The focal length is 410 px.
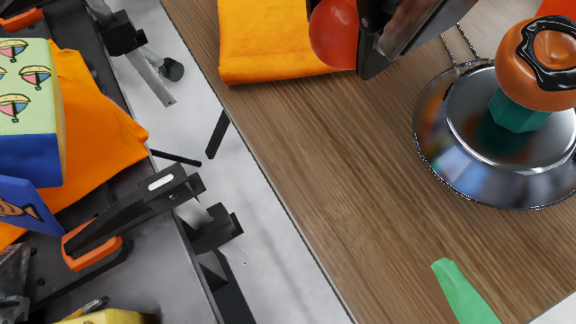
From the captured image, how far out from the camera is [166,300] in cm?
28.6

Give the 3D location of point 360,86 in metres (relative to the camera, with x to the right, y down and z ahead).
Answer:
(0.062, -0.065, 0.350)

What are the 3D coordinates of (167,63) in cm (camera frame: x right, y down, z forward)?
(-35.8, -29.4, 121.4)

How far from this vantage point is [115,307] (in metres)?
0.288

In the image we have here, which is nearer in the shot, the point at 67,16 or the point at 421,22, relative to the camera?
the point at 421,22

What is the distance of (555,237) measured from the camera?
281 millimetres

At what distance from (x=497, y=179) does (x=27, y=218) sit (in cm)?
31.9

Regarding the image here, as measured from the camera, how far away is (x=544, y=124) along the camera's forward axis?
29.1cm

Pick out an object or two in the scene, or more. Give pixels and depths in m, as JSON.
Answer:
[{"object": "bar clamp", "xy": [213, 235], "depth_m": 0.364}]

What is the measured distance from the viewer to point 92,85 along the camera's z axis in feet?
1.177

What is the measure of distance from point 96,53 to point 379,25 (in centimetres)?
31.8

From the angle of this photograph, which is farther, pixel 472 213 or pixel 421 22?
pixel 472 213

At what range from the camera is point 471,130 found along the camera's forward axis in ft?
0.971

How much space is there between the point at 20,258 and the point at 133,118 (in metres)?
0.139

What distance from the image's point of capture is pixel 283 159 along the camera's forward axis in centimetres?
32.8

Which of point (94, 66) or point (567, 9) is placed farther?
point (94, 66)

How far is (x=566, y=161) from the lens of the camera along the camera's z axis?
0.280 metres

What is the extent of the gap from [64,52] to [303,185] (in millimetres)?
252
